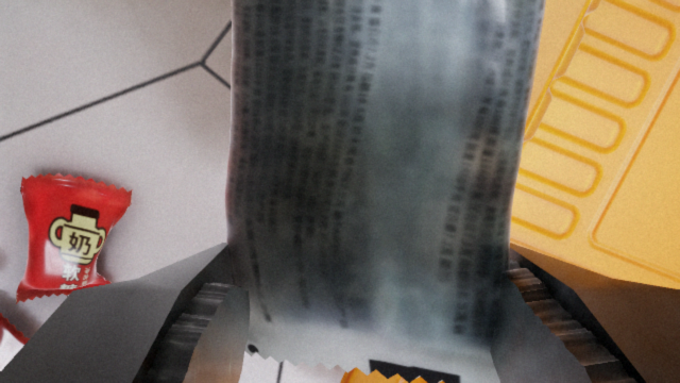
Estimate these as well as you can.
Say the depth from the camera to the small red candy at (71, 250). Its depth is about 20.1 cm.
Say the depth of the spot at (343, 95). Its depth is about 8.6 cm.
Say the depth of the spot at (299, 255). Its depth is about 9.6 cm.
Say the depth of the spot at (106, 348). Its depth is about 6.1 cm.
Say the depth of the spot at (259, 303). Its depth is about 10.6 cm.
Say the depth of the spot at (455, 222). Its depth is about 8.8 cm.
